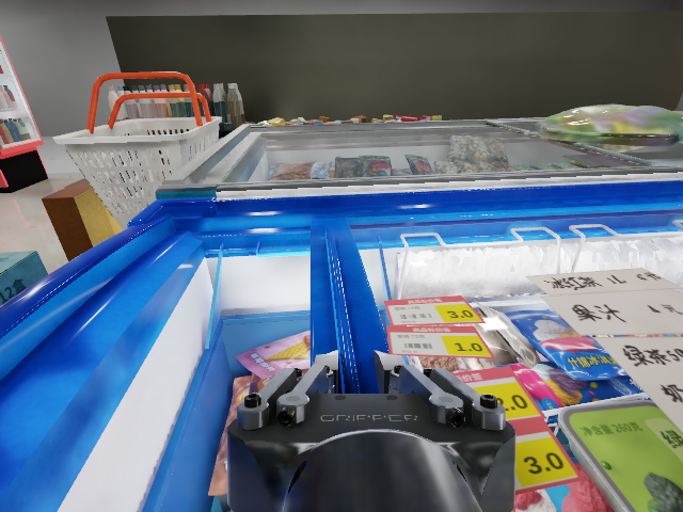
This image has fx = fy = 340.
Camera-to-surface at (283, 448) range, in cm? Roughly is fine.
10

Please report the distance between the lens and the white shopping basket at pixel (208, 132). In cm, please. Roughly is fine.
102

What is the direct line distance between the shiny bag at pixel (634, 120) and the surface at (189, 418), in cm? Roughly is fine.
108

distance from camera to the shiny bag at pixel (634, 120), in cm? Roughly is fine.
81

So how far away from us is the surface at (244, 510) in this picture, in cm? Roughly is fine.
10

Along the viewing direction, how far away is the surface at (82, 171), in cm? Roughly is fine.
84

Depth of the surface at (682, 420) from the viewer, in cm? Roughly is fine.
18

